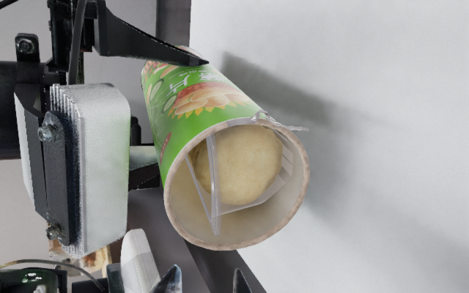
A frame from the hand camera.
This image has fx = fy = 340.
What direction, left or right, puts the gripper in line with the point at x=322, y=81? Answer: right
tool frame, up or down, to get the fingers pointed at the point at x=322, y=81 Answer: up
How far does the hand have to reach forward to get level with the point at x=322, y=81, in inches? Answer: about 4.6 inches
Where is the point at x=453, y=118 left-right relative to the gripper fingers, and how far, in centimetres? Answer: right 9.0 centimetres
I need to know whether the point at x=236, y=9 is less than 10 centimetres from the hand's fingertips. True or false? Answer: false
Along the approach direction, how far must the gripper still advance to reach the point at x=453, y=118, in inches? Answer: about 1.8 inches
